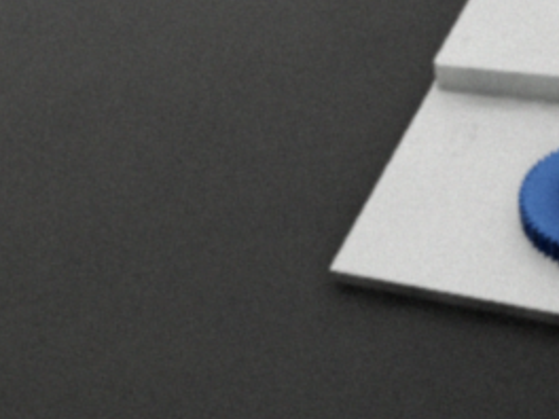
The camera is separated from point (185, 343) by 38.3 centimeters.
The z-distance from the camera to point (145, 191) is 45.5 centimeters.
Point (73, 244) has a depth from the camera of 43.8 centimeters.
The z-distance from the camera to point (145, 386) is 37.2 centimeters.
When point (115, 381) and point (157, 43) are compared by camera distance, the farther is point (157, 43).
